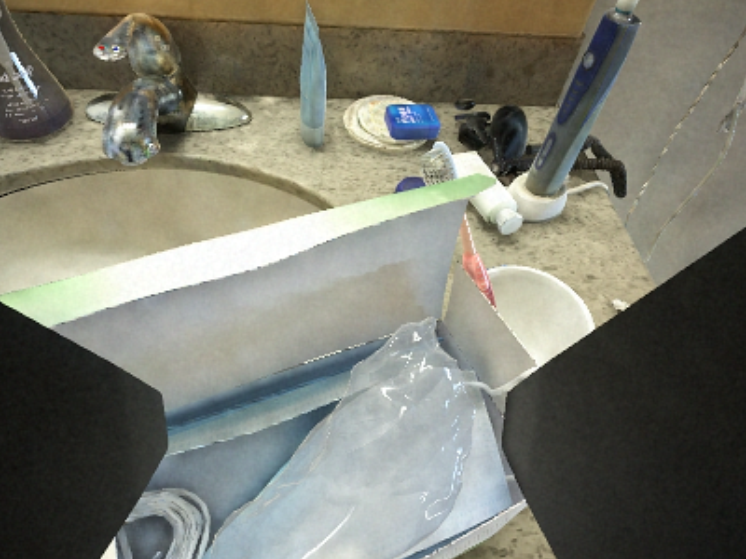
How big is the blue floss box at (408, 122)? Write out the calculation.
True size ≈ 5.6 cm
Edge pixels: (384, 122), (439, 122)
Size in pixels = 439 − 384 = 55 px
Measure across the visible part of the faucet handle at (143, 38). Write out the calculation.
True size ≈ 5.0 cm
Edge pixels: (132, 67), (153, 16)
Size in pixels = √((153 − 132)² + (67 − 16)²) = 55 px
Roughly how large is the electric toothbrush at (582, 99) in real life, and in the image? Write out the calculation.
True size ≈ 15.0 cm
Edge pixels: (535, 195), (625, 15)
Size in pixels = √((625 − 535)² + (195 − 15)²) = 201 px
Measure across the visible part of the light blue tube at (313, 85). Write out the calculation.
True size ≈ 9.6 cm
Edge pixels: (313, 18), (313, 128)
Size in pixels = 128 − 18 = 110 px
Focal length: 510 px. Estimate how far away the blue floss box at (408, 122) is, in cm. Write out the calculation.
Depth = focal length × true size / size in pixels = 510 × 5.6 / 55 = 51.9 cm
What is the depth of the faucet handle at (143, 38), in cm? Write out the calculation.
Depth = focal length × true size / size in pixels = 510 × 5.0 / 55 = 46.4 cm
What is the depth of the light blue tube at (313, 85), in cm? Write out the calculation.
Depth = focal length × true size / size in pixels = 510 × 9.6 / 110 = 44.5 cm
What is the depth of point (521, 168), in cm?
50.2
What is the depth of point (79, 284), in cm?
14.8
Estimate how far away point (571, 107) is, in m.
0.39
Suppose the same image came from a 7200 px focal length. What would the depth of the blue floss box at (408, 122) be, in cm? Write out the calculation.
Depth = focal length × true size / size in pixels = 7200 × 5.6 / 55 = 733.1 cm
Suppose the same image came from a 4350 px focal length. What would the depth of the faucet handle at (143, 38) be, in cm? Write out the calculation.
Depth = focal length × true size / size in pixels = 4350 × 5.0 / 55 = 395.5 cm
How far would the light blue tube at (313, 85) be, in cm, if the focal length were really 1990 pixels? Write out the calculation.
Depth = focal length × true size / size in pixels = 1990 × 9.6 / 110 = 173.7 cm
